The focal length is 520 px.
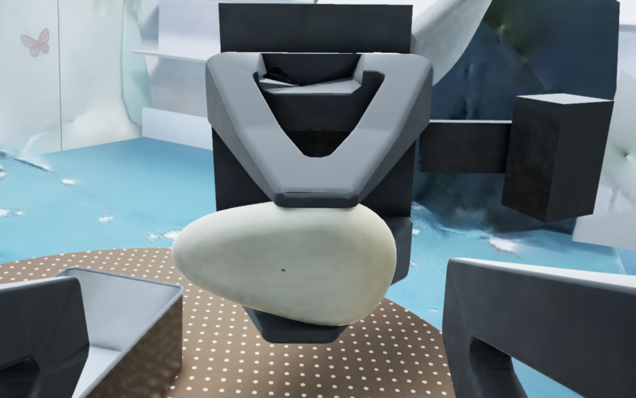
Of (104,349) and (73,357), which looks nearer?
(73,357)

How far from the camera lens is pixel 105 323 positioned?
40.8 cm

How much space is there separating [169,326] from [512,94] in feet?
4.006

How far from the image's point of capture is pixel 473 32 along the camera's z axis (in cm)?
35.4

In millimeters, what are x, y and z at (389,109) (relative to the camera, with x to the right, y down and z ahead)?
(18, -22, 127)

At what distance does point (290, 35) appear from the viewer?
175mm

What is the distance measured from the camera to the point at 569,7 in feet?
4.083

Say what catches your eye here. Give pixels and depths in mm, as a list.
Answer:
- pale green pendant (240, 245): 95 mm

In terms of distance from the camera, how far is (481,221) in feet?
4.742

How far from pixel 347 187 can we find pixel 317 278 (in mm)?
18

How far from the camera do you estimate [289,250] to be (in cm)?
9.5

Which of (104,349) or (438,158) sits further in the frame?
(104,349)

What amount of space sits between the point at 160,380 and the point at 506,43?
4.149 feet

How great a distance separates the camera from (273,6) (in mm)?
173

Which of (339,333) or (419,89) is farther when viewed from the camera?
(419,89)

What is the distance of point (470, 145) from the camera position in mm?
201

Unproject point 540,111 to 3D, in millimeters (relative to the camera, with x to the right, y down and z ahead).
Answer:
(77, -31, 180)

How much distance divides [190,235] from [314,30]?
10.4 cm
